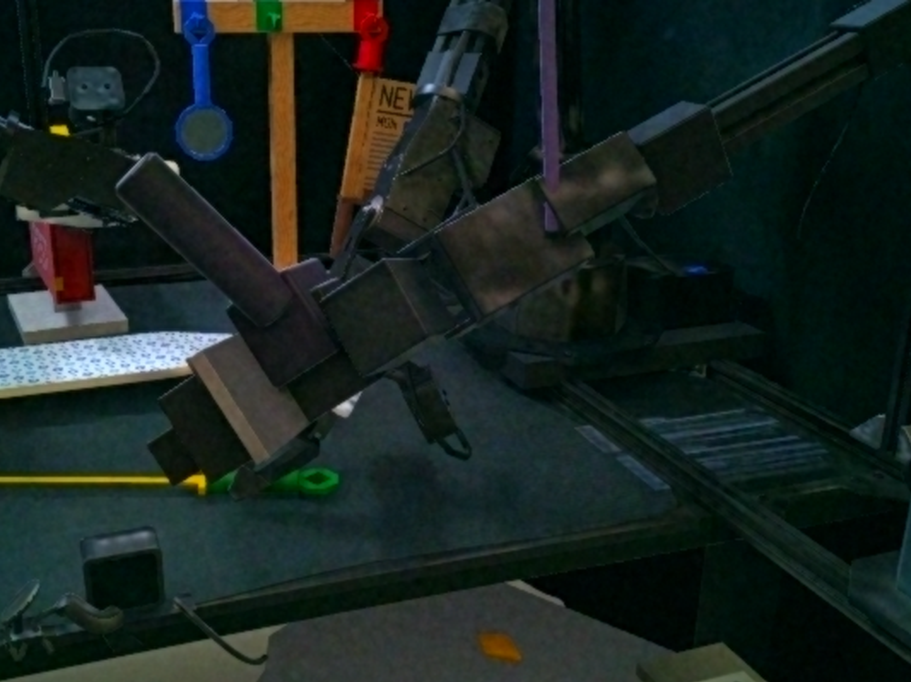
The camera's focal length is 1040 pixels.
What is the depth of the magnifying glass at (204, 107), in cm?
111.2
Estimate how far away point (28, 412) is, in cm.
93.8
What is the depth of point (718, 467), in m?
0.844
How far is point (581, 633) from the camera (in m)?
0.877
